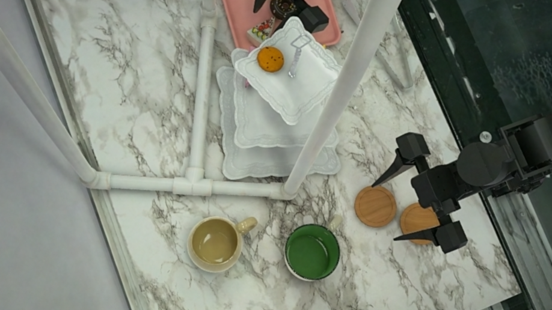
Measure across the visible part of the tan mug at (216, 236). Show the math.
Real span ≈ 9.6 cm
Edges: (196, 225), (241, 250)
Apparent span = √((241 − 196)² + (250 − 225)²) = 51 px
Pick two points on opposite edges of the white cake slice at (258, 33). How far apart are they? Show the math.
Real span ≈ 6.6 cm
Edges: (250, 41), (274, 20)
Apparent span = √((274 − 250)² + (41 − 20)²) = 32 px
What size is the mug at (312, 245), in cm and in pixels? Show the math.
Real span ≈ 10.5 cm
Edges: (310, 281), (314, 223)
Apparent span = √((314 − 310)² + (281 − 223)²) = 58 px
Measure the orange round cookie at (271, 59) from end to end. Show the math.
Real span ≈ 4.4 cm
Edges: (257, 59), (284, 59)
Apparent span = 284 − 257 = 27 px
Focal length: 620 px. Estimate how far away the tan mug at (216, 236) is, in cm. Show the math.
Depth = focal length × real span / apparent span = 620 × 9.6 / 51 = 116.7 cm
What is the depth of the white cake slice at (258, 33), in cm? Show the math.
Depth = focal length × real span / apparent span = 620 × 6.6 / 32 = 127.9 cm
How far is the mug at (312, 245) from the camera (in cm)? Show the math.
Depth = focal length × real span / apparent span = 620 × 10.5 / 58 = 112.2 cm
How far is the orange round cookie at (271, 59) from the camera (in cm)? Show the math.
Depth = focal length × real span / apparent span = 620 × 4.4 / 27 = 101.0 cm
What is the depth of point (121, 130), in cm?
121.7
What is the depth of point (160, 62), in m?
1.254
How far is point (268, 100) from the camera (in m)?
0.990
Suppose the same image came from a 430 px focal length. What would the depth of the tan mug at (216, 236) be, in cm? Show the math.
Depth = focal length × real span / apparent span = 430 × 9.6 / 51 = 80.9 cm
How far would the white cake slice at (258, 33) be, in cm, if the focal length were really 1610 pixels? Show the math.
Depth = focal length × real span / apparent span = 1610 × 6.6 / 32 = 332.1 cm
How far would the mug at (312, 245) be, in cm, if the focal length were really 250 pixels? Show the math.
Depth = focal length × real span / apparent span = 250 × 10.5 / 58 = 45.3 cm
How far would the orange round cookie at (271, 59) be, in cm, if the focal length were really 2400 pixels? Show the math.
Depth = focal length × real span / apparent span = 2400 × 4.4 / 27 = 391.1 cm
